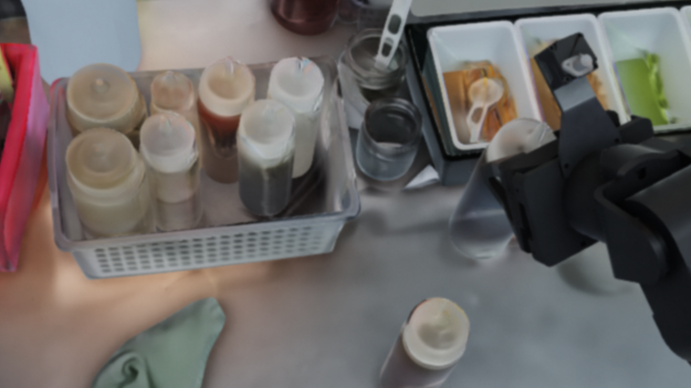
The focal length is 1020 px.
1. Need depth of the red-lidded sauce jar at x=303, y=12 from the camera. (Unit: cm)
approximately 107 centimeters
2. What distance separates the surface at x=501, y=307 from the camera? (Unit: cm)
approximately 99 centimeters
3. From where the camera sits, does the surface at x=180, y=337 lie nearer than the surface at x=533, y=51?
yes
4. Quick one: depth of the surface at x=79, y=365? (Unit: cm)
approximately 93 centimeters
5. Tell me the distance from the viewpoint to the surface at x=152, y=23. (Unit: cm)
approximately 109 centimeters
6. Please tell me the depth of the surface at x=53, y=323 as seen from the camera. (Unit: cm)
approximately 95 centimeters
